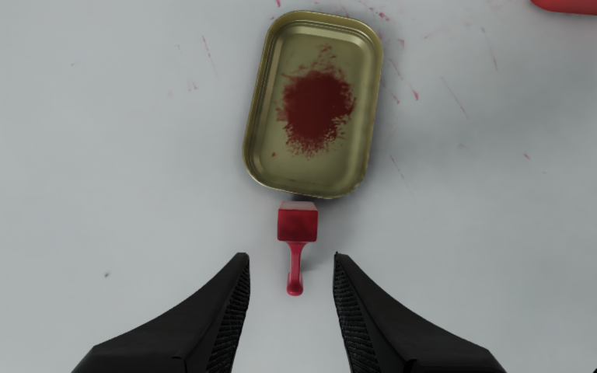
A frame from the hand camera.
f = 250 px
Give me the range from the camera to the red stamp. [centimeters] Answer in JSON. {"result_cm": 13.4}
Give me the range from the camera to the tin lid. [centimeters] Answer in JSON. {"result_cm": 19.1}
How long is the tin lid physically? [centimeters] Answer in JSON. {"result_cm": 13.7}
